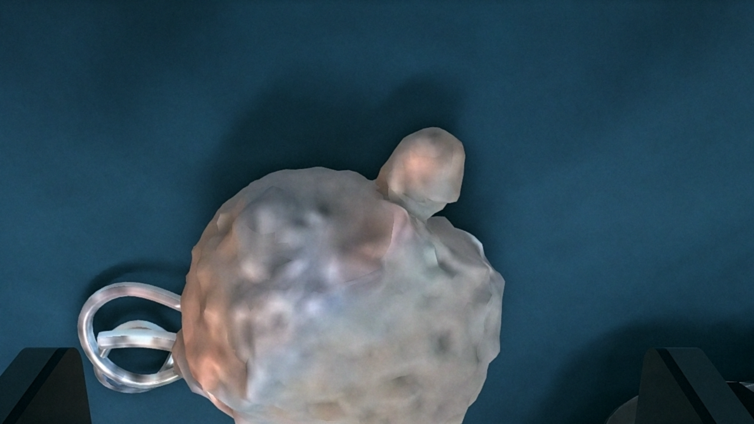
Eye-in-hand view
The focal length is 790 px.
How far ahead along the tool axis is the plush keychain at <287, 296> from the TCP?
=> The plush keychain at <287, 296> is 1.0 cm ahead.
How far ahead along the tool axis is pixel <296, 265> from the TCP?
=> Pixel <296, 265> is 1.4 cm ahead.
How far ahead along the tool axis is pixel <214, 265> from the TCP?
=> Pixel <214, 265> is 2.1 cm ahead.
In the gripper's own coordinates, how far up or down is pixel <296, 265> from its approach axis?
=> Shift 1.3 cm up.
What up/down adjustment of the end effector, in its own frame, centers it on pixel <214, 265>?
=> Move 1.0 cm up.
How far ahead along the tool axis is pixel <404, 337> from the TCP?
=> Pixel <404, 337> is 1.6 cm ahead.
